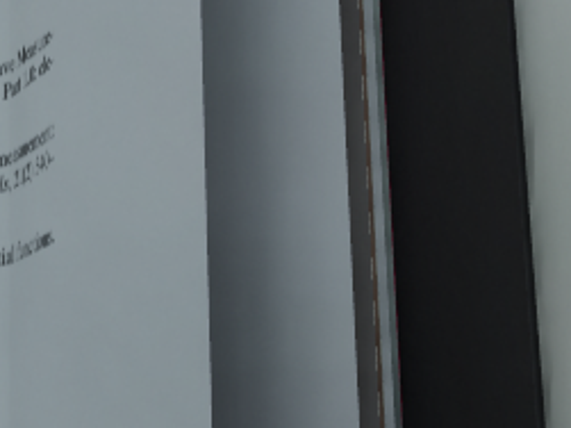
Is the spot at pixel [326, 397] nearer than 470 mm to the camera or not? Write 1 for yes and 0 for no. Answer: 1
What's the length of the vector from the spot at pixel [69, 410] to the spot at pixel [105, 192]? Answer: 28 mm
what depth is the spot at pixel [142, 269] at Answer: 192 mm
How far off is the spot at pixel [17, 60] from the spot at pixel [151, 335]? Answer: 61 mm
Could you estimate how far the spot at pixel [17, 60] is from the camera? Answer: 233 mm
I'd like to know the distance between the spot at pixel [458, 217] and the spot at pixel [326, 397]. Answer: 25 mm
